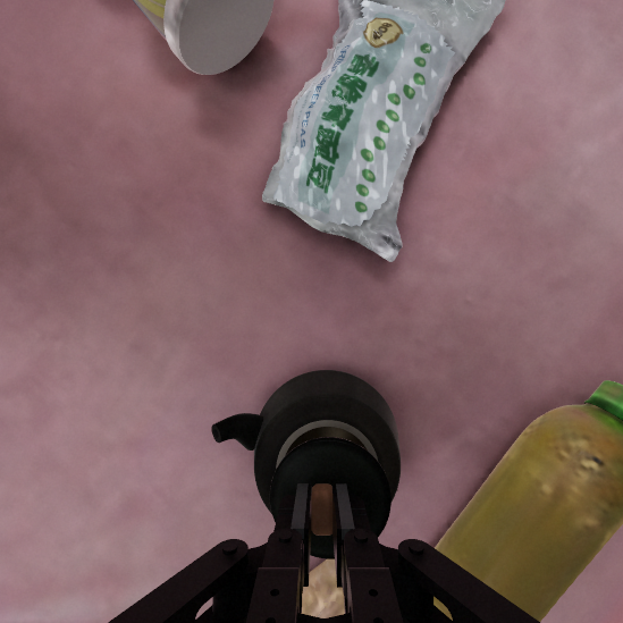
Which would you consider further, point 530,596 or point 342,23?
point 342,23

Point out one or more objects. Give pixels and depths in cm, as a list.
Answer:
- yellow green drink bottle (520,508): 20.4 cm
- snack packet (346,129): 21.7 cm

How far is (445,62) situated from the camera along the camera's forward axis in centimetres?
23.0

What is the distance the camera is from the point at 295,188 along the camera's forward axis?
0.236 m

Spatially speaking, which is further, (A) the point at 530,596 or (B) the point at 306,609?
(B) the point at 306,609

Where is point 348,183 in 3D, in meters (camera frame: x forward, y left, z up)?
(0.228, -0.024, 0.081)

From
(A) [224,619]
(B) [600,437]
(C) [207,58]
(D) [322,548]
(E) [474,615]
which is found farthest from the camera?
(C) [207,58]

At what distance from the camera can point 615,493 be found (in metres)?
0.190

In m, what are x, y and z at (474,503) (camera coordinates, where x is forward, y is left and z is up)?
(0.230, -0.105, -0.123)

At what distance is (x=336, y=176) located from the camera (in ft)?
0.738

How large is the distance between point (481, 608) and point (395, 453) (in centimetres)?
10.7

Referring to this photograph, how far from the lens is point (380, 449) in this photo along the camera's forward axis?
20.4 cm

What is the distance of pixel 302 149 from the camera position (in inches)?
9.07

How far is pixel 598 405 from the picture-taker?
21.7 cm

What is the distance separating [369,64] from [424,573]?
25.3 centimetres

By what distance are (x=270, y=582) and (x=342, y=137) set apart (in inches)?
8.49

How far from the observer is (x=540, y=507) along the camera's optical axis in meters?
0.199

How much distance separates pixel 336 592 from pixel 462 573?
0.175 m
